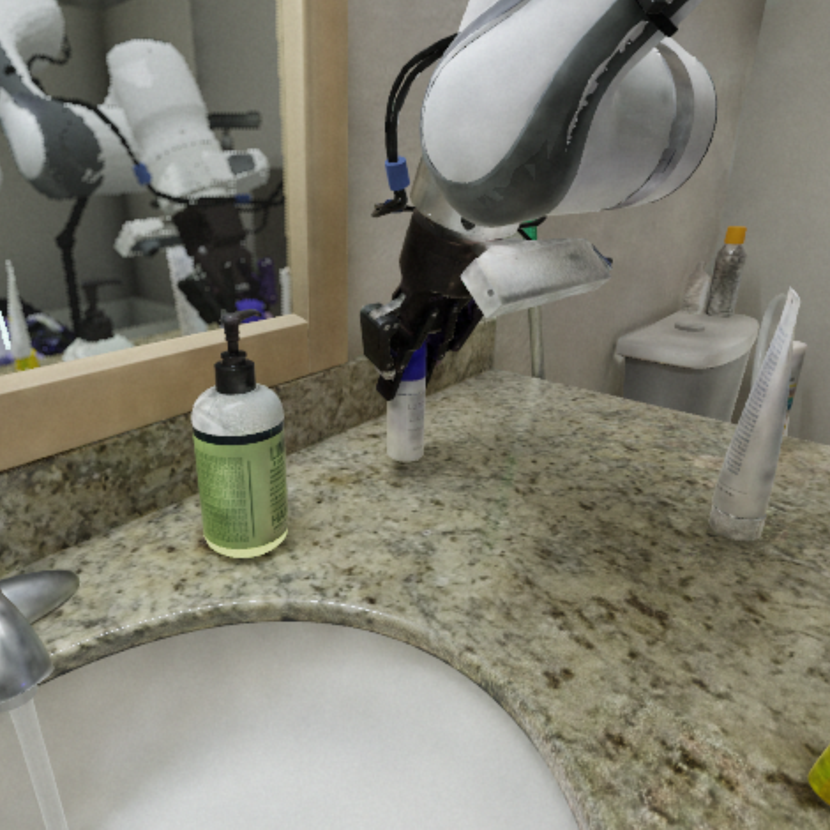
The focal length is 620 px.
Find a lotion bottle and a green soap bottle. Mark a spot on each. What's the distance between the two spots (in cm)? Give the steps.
Lotion bottle: at (407, 394), depth ≈ 57.7 cm
Green soap bottle: at (228, 484), depth ≈ 44.6 cm
Offset across the image ≈ 15.5 cm
Depth offset = 57.7 − 44.6 = 13.1 cm
Total distance = √(offset across the image² + depth offset²) = √(15.5² + 13.1²) = 20.3 cm
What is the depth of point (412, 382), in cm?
57.3
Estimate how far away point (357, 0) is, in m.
0.591
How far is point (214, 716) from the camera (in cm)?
46.5
